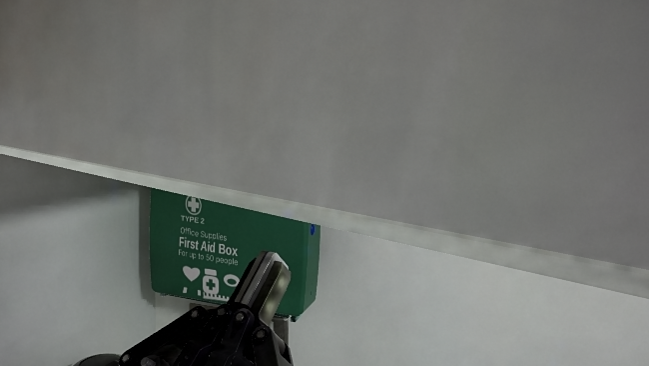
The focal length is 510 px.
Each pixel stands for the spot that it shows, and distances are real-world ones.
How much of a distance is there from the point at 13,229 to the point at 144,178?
662 millimetres

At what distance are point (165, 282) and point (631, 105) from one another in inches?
41.12

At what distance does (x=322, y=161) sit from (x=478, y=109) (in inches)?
2.54

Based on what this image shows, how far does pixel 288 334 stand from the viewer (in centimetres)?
109.2

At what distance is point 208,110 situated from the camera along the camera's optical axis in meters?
0.239

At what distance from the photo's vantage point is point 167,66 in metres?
0.258

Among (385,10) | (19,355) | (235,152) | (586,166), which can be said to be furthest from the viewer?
(19,355)

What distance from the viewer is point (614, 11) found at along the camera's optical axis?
0.425 feet

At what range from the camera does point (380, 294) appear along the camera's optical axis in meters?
1.024

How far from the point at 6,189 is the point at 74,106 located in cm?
57.8

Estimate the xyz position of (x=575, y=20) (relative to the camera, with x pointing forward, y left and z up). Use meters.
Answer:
(0.135, -0.066, 0.043)

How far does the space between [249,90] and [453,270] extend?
0.833 metres

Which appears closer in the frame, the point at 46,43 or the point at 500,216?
the point at 500,216

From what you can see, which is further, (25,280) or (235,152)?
(25,280)

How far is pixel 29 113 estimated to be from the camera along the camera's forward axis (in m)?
0.380

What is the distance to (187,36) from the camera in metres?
0.246

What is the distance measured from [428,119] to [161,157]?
159 mm

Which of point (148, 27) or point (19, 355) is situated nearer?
point (148, 27)

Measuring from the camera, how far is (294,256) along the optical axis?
3.161 ft

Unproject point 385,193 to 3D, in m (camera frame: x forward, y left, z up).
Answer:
(0.177, -0.021, -0.004)

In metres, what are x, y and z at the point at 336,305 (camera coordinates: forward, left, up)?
(1.055, -0.026, -0.256)

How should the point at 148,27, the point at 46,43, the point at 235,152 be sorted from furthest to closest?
the point at 46,43, the point at 148,27, the point at 235,152

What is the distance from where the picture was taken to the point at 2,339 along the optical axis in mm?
804
